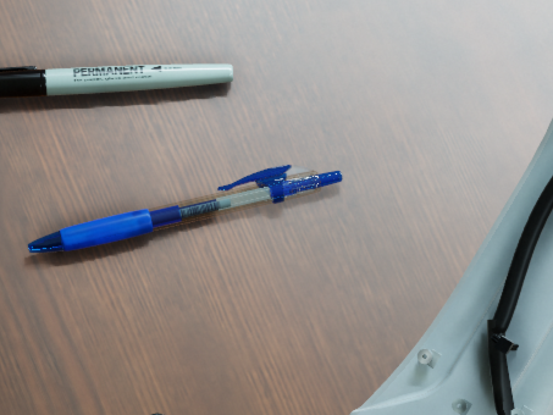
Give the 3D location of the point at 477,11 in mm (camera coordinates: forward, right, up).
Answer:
(1369, 96, 93)

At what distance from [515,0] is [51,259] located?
0.256 metres

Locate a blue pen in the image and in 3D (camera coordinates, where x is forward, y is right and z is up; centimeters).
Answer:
[76, 236], at (130.2, -9.0, -1.3)

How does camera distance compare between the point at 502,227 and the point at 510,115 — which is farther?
the point at 510,115

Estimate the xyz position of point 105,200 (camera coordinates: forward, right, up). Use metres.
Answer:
(1.322, -0.078, 0.003)

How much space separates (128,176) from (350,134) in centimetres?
10.5

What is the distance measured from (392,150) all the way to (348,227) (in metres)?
0.045

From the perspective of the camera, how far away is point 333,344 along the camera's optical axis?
51.00 inches

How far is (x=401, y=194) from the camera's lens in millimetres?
1328

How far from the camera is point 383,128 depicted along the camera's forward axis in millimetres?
1341

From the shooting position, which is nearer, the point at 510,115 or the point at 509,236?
the point at 509,236

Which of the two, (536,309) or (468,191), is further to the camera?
(468,191)

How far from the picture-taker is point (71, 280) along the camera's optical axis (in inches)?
51.36

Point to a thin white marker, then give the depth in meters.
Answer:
(97, 81), 1.335 meters

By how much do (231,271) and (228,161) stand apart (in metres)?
0.055

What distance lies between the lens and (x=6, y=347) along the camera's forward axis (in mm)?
1290

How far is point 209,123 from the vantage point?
1.340 m

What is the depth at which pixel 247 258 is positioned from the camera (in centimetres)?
131.2

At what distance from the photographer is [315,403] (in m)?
1.283
